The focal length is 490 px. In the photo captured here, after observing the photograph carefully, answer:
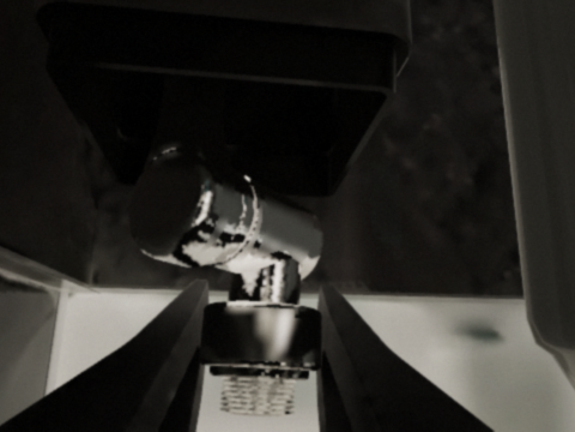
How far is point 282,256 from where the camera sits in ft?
0.341

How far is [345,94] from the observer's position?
0.136m

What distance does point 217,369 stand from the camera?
98 mm

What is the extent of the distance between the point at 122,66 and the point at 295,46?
0.030 metres

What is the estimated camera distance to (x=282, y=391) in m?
0.098

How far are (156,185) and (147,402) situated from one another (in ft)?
0.132

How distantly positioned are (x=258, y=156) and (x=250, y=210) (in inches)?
1.99

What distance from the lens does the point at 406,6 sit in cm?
9.0

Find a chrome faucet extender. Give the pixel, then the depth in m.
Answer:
(191,153), 0.089 m

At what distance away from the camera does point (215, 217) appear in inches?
3.38

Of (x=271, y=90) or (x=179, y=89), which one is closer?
(x=179, y=89)

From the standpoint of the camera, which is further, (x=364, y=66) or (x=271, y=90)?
(x=271, y=90)

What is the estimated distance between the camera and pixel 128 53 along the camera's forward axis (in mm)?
81

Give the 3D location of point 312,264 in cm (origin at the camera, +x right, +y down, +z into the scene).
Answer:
(0.6, 1.1, 11.3)

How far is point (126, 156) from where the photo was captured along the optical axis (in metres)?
0.136

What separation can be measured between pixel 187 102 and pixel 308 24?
2.7cm

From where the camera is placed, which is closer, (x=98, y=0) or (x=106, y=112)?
(x=98, y=0)

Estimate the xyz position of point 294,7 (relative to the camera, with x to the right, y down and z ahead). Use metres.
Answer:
(0.001, -0.036, 0.084)
